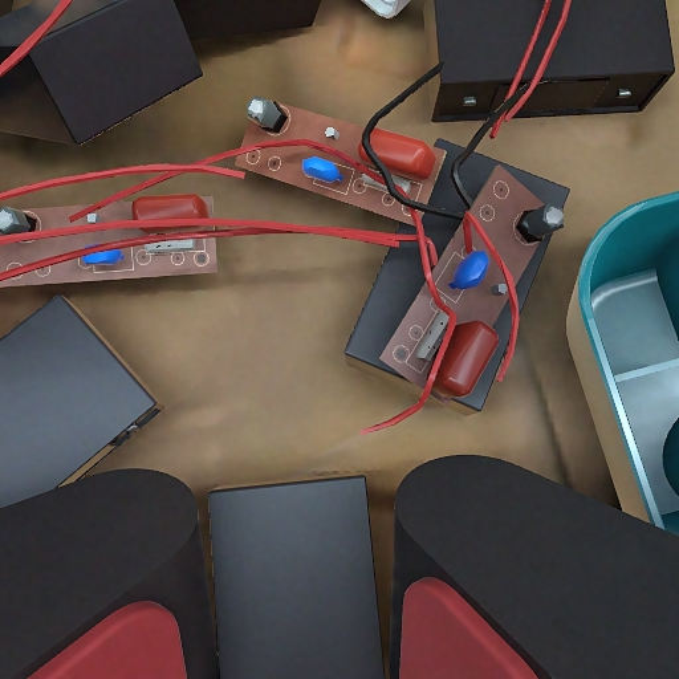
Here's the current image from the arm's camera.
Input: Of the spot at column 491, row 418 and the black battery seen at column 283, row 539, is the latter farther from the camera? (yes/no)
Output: No
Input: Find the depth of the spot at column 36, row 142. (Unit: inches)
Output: 6.2 in
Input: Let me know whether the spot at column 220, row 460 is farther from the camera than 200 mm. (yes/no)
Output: No
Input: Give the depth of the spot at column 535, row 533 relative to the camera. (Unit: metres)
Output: 0.100 m
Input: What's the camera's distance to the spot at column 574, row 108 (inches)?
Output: 6.1 in
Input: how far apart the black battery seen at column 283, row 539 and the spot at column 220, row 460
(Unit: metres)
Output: 0.031 m
